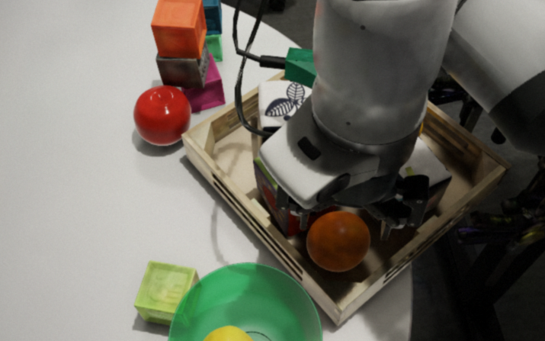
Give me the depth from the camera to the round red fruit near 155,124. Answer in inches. 27.7
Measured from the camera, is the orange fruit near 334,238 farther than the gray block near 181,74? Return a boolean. false
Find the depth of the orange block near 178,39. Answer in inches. 26.7
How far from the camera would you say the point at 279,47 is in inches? 33.8
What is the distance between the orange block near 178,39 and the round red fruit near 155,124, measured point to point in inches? 4.4
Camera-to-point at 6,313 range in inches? 25.2
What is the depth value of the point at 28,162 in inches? 29.6
